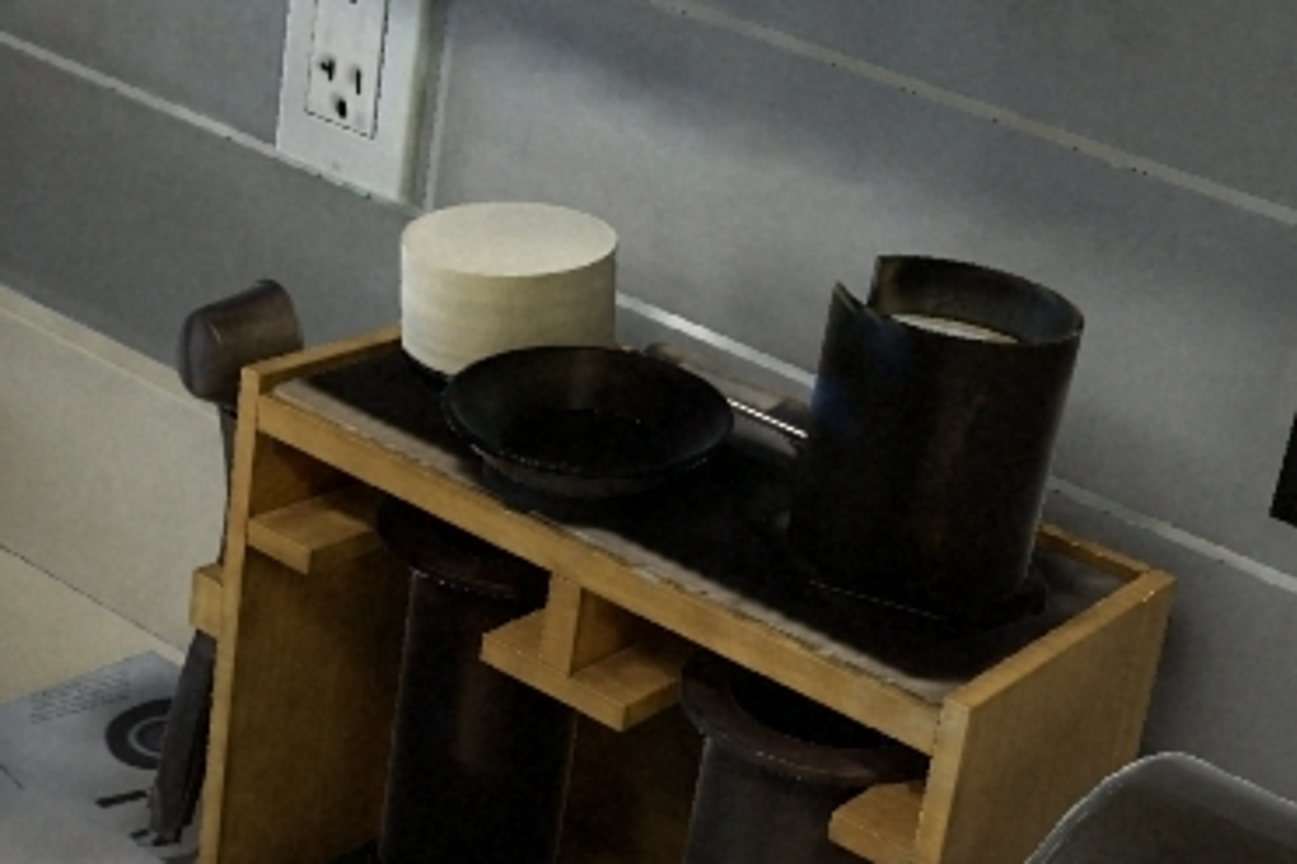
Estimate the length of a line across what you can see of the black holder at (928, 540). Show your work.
Real size ≈ 6.6 cm
Edges: (807, 415), (1048, 475)
Size in the image = √((1048 - 807)² + (475 - 415)²) = 248 px
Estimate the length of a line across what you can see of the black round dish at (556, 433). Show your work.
Real size ≈ 7.7 cm
Edges: (454, 433), (733, 433)
Size in the image = 733 - 454 = 279 px
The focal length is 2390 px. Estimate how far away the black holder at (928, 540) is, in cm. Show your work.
Distance from the camera = focal length · real size / size in the image = 2390 · 6.6 / 248 = 63.6 cm
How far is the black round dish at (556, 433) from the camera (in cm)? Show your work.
Distance from the camera = focal length · real size / size in the image = 2390 · 7.7 / 279 = 66.0 cm
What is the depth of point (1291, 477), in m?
0.674
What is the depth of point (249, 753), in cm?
74.4
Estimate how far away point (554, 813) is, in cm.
74.7
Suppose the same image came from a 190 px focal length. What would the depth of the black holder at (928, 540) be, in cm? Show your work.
Distance from the camera = focal length · real size / size in the image = 190 · 6.6 / 248 = 5.1 cm
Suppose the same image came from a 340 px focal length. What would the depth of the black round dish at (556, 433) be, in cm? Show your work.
Distance from the camera = focal length · real size / size in the image = 340 · 7.7 / 279 = 9.4 cm
